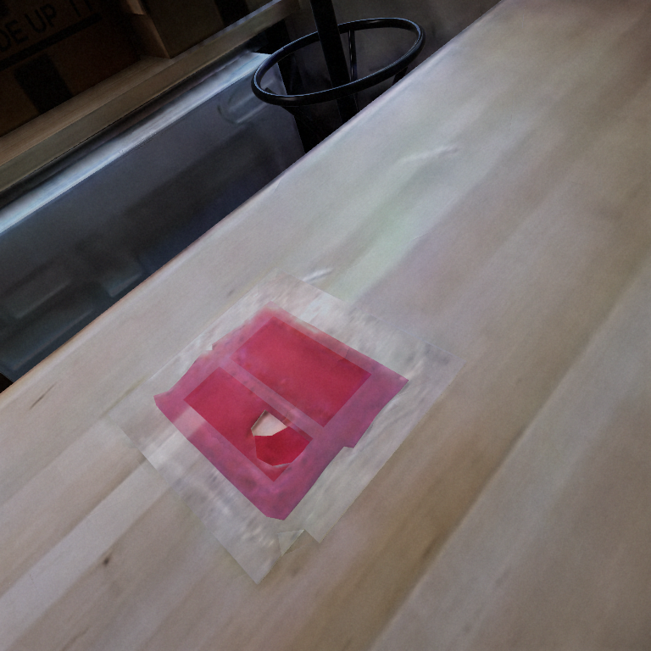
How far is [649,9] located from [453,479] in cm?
67.8

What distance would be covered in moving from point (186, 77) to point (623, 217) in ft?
3.045

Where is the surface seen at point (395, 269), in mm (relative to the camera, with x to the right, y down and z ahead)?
(61, -48, 423)

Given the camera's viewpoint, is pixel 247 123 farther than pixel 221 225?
Yes

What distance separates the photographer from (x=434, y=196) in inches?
18.77

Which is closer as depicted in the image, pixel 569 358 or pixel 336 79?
pixel 569 358

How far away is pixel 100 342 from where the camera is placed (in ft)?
1.512

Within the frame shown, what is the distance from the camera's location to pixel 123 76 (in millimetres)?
1015

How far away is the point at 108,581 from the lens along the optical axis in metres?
0.305

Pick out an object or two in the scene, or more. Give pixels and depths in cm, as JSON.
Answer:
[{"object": "red sheet", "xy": [197, 414], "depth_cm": 37.1}, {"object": "coat stand", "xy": [351, 87], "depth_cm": 76.2}]

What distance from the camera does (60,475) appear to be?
369 millimetres

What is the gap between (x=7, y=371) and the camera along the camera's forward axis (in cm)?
95.4

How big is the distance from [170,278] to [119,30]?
813mm

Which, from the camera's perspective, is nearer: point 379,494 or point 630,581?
point 630,581

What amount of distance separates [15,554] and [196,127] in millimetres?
897

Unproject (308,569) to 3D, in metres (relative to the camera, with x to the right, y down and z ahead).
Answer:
(-0.010, 0.140, 0.279)

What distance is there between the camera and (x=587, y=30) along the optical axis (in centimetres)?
62.1

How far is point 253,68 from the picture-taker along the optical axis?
105.9 cm
